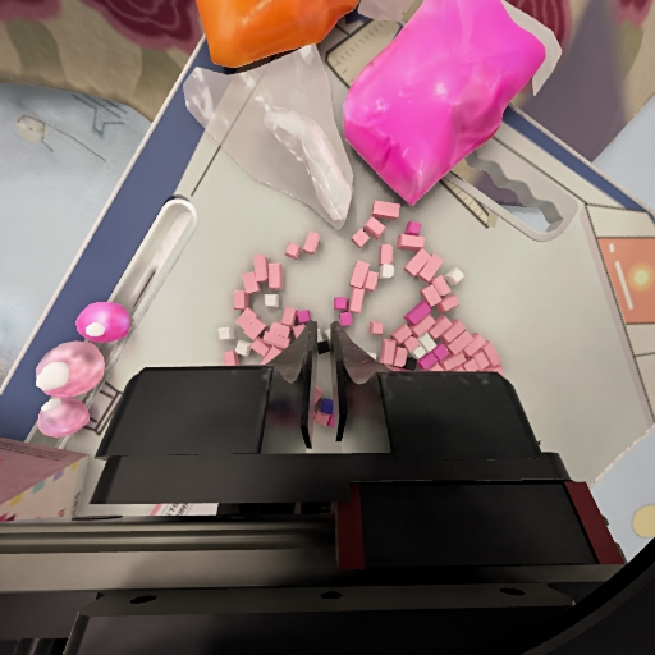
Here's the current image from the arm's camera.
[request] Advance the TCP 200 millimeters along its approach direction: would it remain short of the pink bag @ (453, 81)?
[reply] No
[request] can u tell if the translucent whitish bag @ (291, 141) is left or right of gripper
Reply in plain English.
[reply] To line up with the translucent whitish bag @ (291, 141), the gripper must shift left.
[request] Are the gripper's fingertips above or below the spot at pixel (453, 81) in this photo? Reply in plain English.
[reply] In the photo, the gripper's fingertips are below the spot at pixel (453, 81).
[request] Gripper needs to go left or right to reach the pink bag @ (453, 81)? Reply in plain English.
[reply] The pink bag @ (453, 81) is positioned to the gripper's right.
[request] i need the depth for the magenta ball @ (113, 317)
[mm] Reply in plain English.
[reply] Along the camera's viewing axis, the magenta ball @ (113, 317) is 156 millimeters out.
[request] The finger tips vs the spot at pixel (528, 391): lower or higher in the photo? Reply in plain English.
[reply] The finger tips are higher in the photo.
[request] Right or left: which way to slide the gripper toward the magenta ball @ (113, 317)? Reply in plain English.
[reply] To bring the tool in line with the magenta ball @ (113, 317), nudge it left.
